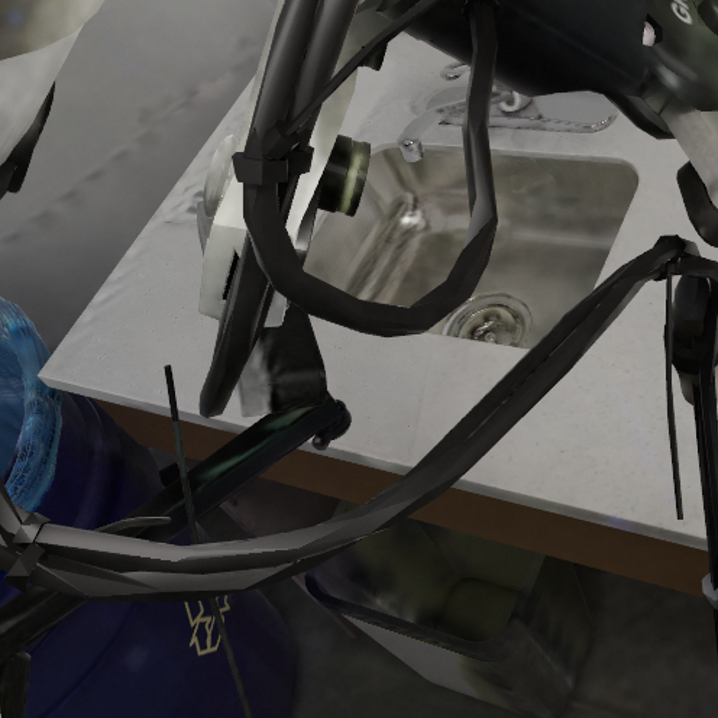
The estimated depth of point (320, 372) from the camera is 60 cm.
Point (490, 537) lies at roughly 118 cm from the camera.
Seen from the camera, of point (242, 355) and point (209, 68) the further one is point (209, 68).
Point (490, 537) and point (242, 355) are 103 cm apart.
Of the two, point (139, 125) and point (414, 242), the one nearest the camera is point (414, 242).
